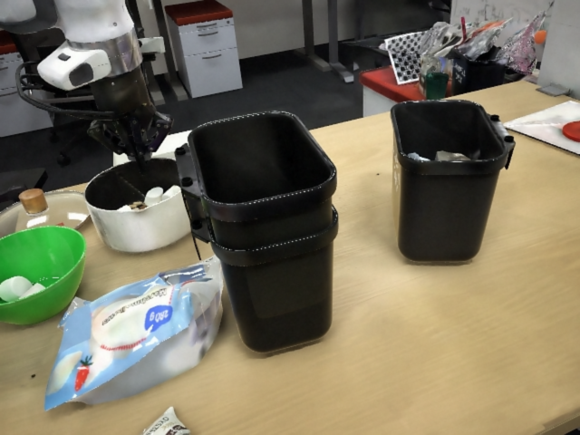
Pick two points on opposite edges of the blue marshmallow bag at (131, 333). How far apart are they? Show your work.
Real size: about 12.0 cm
Edges: (118, 288), (148, 389)
Size in pixels = sqrt((148 - 118)^2 + (389 - 288)^2) = 105 px
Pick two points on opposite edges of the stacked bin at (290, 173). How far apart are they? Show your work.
Real size: about 14.2 cm
Edges: (182, 195), (334, 164)
Size in pixels = sqrt((334 - 182)^2 + (195 - 164)^2) = 155 px
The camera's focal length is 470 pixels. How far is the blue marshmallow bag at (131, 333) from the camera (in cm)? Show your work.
Distance = focal length * real size / size in pixels = 470 * 12.0 / 105 = 53.7 cm
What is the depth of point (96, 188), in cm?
75.3
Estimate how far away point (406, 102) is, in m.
0.683
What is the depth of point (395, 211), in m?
0.662
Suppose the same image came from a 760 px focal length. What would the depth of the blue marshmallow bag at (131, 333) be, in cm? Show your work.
Distance = focal length * real size / size in pixels = 760 * 12.0 / 105 = 86.9 cm
